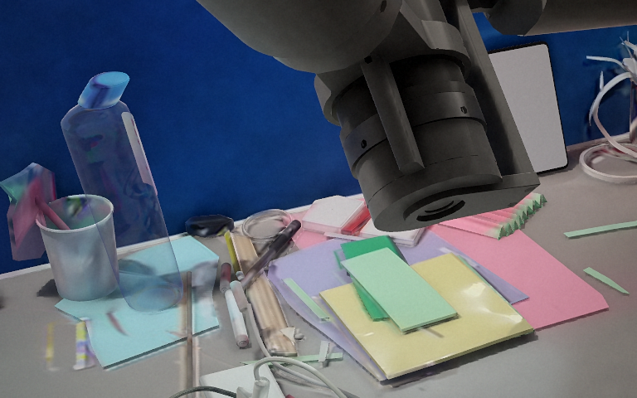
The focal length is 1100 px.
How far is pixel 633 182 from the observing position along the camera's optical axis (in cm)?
120.9

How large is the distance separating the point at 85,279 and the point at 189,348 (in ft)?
0.468

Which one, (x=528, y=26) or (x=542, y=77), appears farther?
(x=542, y=77)

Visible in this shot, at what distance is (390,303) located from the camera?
997 mm

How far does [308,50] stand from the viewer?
1.359 feet

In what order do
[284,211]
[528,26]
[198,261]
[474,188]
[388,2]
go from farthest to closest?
[284,211] → [198,261] → [528,26] → [474,188] → [388,2]

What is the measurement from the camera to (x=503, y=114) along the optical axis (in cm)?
54.4

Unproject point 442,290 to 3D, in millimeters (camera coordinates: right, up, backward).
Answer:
(115, -85, -1020)

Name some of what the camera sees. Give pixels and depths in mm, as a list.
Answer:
- light blue paper sheet (109, 341): 997 mm
- yellow paper pack (485, 317): 977 mm
- pink paper sheet (571, 293): 1019 mm
- light green paper strip (410, 292): 1011 mm

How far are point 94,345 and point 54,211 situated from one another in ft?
0.507

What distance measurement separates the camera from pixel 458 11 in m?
0.563

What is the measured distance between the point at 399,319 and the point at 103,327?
275mm

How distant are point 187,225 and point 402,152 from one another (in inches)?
27.58

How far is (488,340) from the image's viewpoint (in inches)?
37.25

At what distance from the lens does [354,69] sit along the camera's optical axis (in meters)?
0.508

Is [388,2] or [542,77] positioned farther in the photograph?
[542,77]

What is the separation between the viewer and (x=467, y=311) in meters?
0.987

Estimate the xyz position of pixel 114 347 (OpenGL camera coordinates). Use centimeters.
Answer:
(-18.3, -13.3, -98.9)
